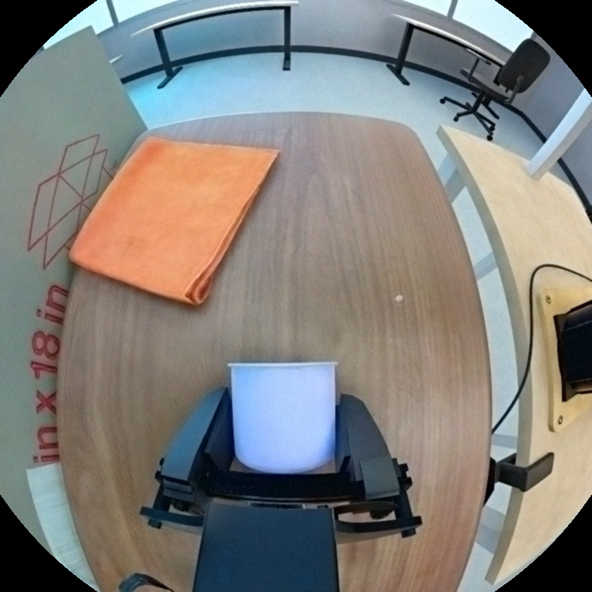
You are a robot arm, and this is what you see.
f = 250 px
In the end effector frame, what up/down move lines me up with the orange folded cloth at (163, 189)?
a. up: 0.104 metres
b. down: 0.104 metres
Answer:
a
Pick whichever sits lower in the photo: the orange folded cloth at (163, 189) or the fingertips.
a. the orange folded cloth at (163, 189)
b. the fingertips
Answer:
b
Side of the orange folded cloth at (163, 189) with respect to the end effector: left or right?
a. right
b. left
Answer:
b
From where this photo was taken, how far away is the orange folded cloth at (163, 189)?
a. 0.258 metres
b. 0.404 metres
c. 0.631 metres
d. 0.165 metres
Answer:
d
